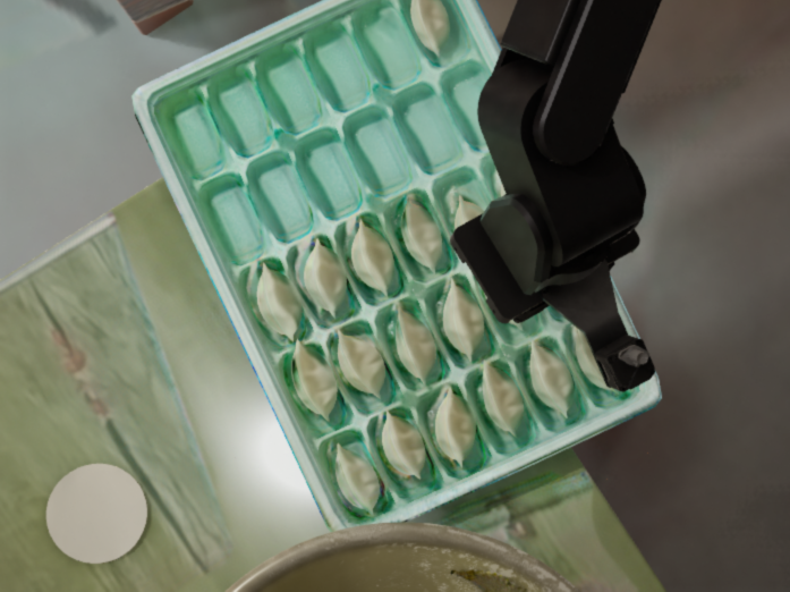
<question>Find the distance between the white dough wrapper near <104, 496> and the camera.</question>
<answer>approximately 6 feet</answer>
